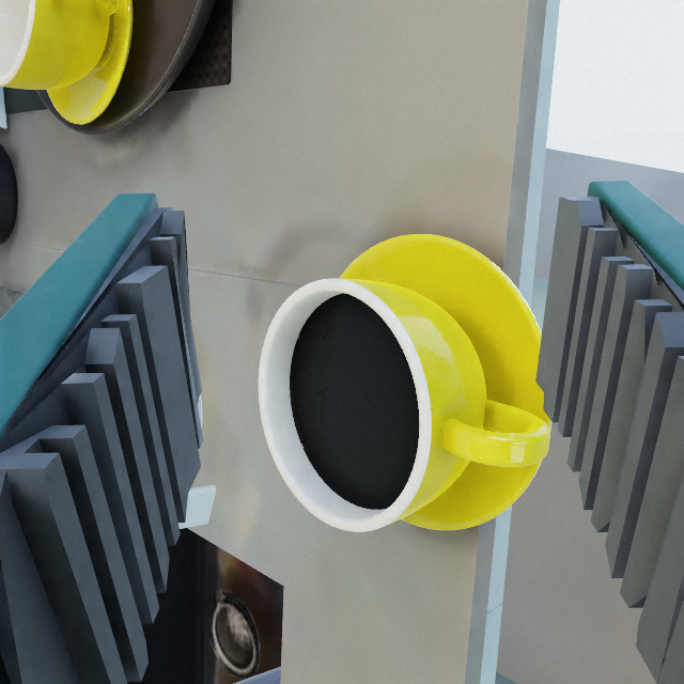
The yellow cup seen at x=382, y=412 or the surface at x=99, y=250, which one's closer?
the surface at x=99, y=250

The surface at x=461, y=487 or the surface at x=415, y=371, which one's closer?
the surface at x=415, y=371

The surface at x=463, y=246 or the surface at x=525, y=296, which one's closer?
the surface at x=463, y=246

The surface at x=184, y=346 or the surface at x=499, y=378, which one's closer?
the surface at x=184, y=346

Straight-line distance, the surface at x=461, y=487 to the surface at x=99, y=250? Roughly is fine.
26 centimetres

